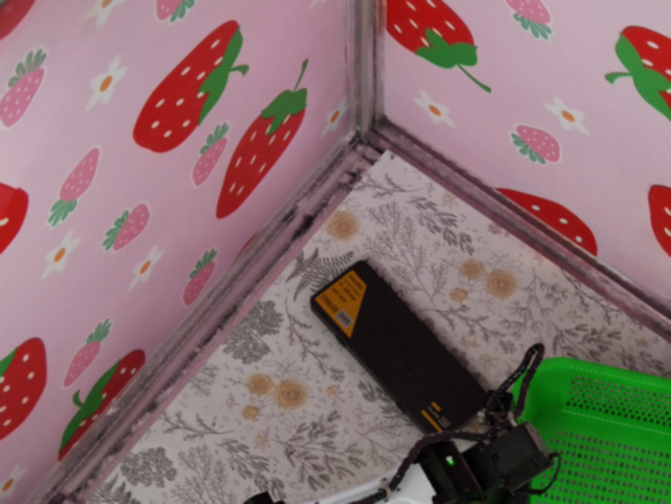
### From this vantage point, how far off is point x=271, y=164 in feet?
about 10.3 feet

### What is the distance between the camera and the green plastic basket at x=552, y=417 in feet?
about 10.2 feet

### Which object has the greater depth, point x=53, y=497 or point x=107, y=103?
point x=53, y=497

